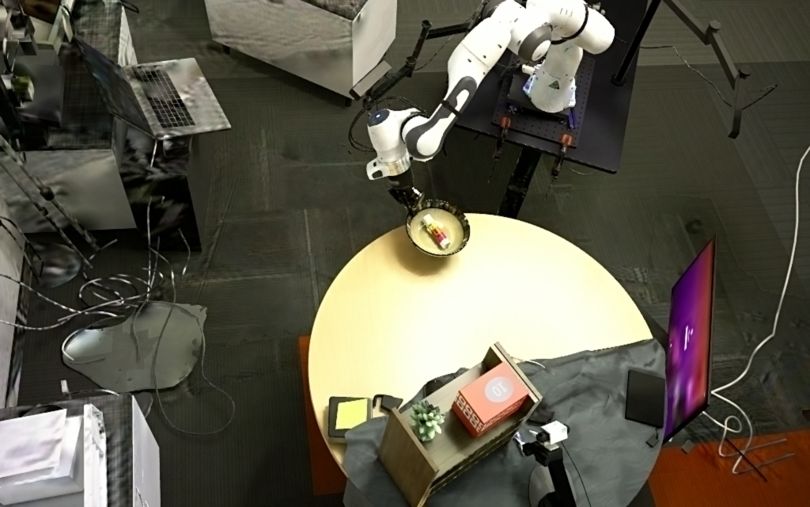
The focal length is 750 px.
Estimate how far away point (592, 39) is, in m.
2.254
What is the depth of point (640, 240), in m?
3.372
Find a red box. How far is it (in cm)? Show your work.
Location: (478, 416)
Edges: (460, 419), (518, 379)
Size in pixels = √((518 - 460)² + (419 - 379)²) = 70 px
Physical size ≈ 16.8 cm
Distance from the camera = focal length · physical size / size in pixels = 750 · 16.8 / 70 = 180.0 cm
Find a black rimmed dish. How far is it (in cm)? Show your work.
Location: (446, 219)
Edges: (405, 228), (469, 228)
Size in pixels = 469 - 405 = 64 px
Physical size ≈ 19.7 cm
Distance from the camera = focal length · physical size / size in pixels = 750 · 19.7 / 64 = 230.9 cm
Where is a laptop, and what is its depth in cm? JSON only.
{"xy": [134, 93], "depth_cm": 274.0}
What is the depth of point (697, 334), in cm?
218.6
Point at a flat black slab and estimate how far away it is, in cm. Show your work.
Location: (640, 385)
Edges: (626, 397), (664, 400)
Size in pixels = √((664 - 626)² + (400 - 397)²) = 38 px
Physical size ≈ 11.1 cm
Distance from the camera = focal length · physical size / size in pixels = 750 · 11.1 / 38 = 219.1 cm
